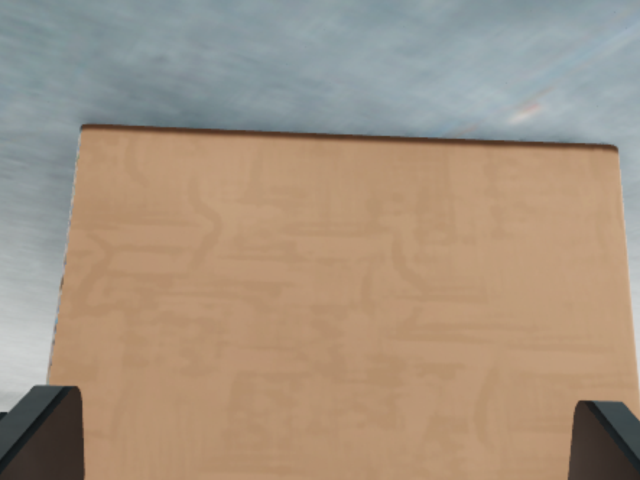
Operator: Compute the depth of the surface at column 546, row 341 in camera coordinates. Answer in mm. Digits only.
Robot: 177
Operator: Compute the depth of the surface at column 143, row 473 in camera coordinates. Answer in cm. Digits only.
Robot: 16.4
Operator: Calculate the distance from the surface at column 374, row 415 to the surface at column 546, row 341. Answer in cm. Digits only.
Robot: 4.0
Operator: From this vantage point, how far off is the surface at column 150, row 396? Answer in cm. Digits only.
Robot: 16.9
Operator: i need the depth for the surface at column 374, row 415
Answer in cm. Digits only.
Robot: 17.0
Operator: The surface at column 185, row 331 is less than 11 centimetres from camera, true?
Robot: No
